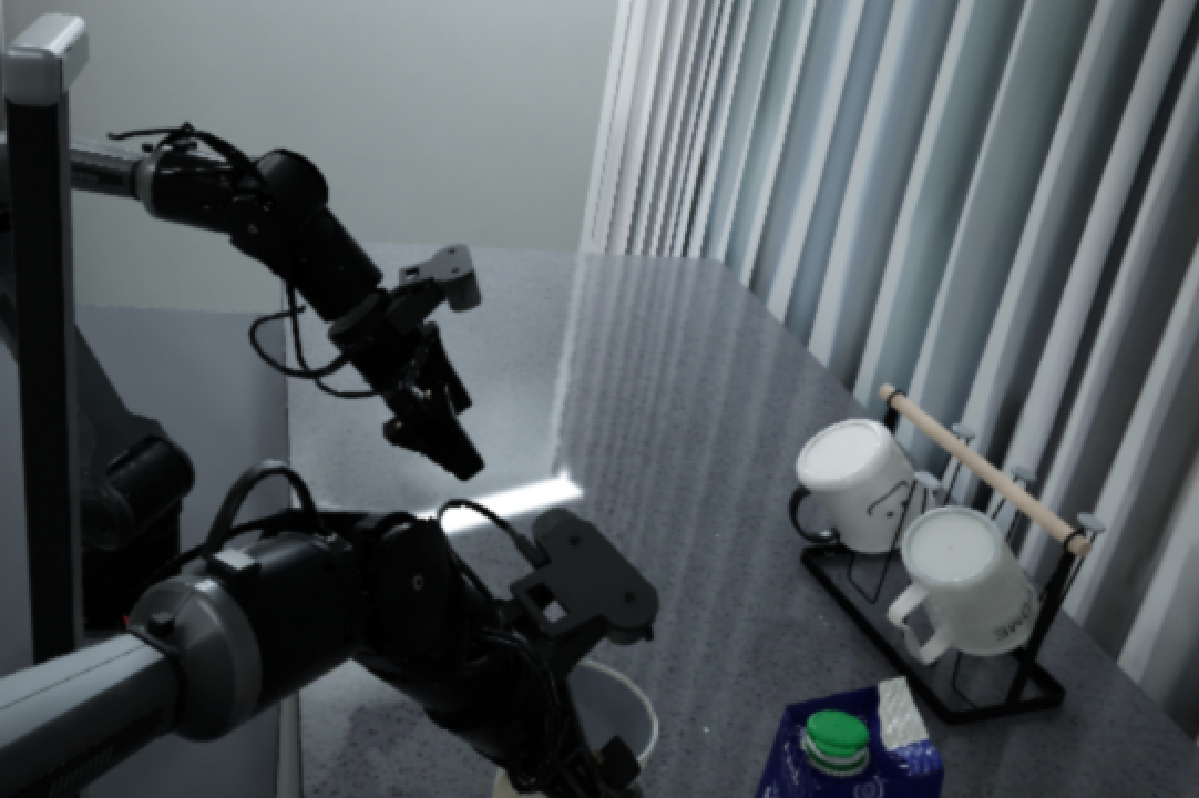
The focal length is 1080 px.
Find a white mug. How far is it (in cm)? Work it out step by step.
Pixel: (951, 559)
Opposite edges: (914, 521), (991, 655)
Apparent size = √((991 - 914)² + (655 - 521)²) = 155 px
True size ≈ 12.1 cm
Distance from the camera = focal length × true size / apparent size = 1080 × 12.1 / 155 = 84.3 cm
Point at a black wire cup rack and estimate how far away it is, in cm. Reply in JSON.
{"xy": [892, 395], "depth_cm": 100.3}
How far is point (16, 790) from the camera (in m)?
0.294
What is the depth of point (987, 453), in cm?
117.8
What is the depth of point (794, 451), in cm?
125.5
